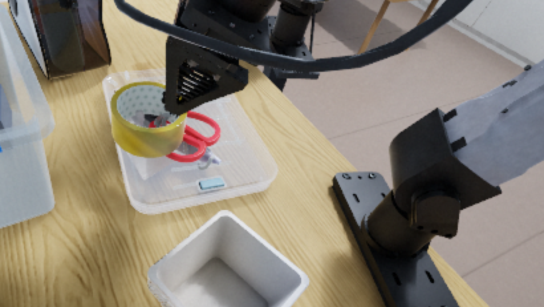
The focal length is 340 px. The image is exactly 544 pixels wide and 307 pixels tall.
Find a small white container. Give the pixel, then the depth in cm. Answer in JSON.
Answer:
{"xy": [234, 305], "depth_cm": 30.5}

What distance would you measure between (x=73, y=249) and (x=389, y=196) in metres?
0.347

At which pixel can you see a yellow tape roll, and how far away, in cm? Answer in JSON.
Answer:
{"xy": [145, 91], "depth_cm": 40.6}

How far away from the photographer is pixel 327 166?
0.523m

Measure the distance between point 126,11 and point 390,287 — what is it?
359 millimetres

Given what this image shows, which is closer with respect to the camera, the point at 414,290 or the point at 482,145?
the point at 482,145

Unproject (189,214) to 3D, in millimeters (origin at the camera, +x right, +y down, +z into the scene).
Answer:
(-102, 75, 394)

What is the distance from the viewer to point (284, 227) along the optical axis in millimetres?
421

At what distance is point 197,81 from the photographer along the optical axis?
27.6cm

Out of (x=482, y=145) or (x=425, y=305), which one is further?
(x=425, y=305)

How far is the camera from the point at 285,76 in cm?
67.3

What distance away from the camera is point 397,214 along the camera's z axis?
0.383m

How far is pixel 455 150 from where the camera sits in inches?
12.47

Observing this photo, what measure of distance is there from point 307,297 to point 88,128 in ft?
1.203

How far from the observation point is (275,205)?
0.443 metres

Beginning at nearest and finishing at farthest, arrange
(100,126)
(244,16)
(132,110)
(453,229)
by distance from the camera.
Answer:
(244,16) < (453,229) < (132,110) < (100,126)

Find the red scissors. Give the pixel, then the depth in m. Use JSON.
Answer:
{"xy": [197, 138], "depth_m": 0.433}

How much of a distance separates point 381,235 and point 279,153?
182 millimetres

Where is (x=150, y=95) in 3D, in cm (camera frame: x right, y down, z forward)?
(-15.4, -7.3, 41.3)

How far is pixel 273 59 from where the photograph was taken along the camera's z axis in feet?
0.612
